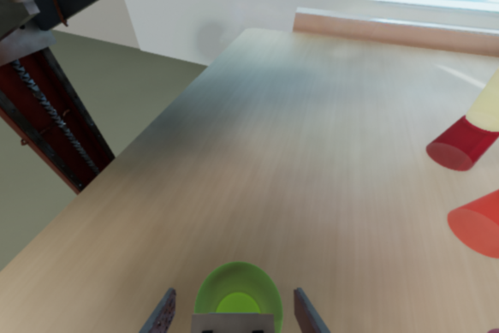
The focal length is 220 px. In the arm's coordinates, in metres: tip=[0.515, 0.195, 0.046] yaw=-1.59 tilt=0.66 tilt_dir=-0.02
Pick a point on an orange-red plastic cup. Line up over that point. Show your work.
Orange-red plastic cup: pixel (477, 232)
Going straight down, the gripper lands at: (235, 318)
Error right in the picture ≈ 0.326 m
Error up in the picture ≈ 0.093 m
Picture right, in the arm's axes = (cos(yaw), sin(yaw)) = (cos(-1.59), sin(-1.59)) = (-0.019, -1.000)
Picture up, in the arm's axes = (-sin(yaw), cos(yaw)) = (1.000, -0.019)
Move = error right × picture right + error up × picture up = 0.326 × (-0.019, -1.000) + 0.093 × (1.000, -0.019) = (0.087, -0.328) m
Target = tip + move = (0.515, 0.195) + (0.087, -0.328) = (0.602, -0.133) m
Distance to move = √(0.087² + (-0.328)²) = 0.339 m
Lined up to begin with (within 0.02 m)? 0.339 ≥ 0.02, so no
